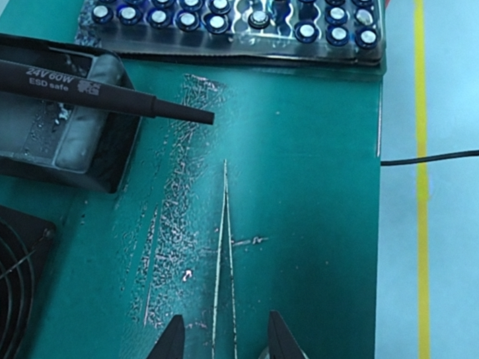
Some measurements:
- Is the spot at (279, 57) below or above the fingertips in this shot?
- above
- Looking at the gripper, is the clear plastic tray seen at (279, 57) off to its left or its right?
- right
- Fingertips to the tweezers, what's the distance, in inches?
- roughly 1.2 inches
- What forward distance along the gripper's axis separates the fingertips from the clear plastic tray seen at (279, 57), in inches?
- roughly 5.8 inches
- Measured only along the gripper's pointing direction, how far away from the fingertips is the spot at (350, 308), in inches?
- roughly 1.0 inches
